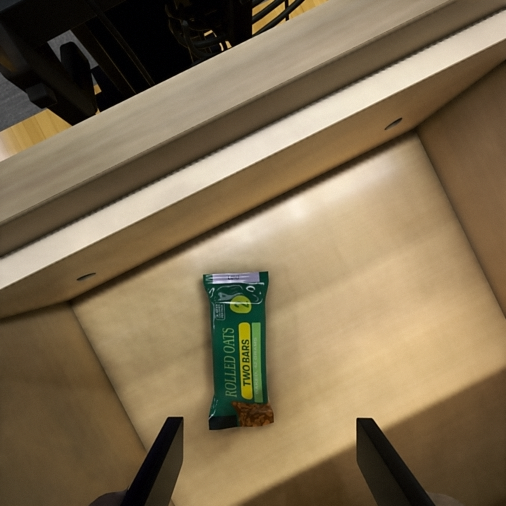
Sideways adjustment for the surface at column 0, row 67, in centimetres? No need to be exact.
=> I'd say 20 cm left.
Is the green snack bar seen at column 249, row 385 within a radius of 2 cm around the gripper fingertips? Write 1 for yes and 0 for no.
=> 0
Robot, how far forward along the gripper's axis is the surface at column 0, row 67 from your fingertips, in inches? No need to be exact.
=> Something like 2 in.
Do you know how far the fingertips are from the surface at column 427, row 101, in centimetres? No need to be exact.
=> The fingertips are 20 cm from the surface at column 427, row 101.
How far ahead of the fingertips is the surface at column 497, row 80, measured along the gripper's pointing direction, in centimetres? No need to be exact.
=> Around 2 cm forward.
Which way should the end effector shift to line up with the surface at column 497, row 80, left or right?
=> Right, I think.
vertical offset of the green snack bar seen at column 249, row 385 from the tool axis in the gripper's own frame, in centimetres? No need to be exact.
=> The TCP, moving up or down in the gripper frame to center on the green snack bar seen at column 249, row 385, needs to go 2 cm down.
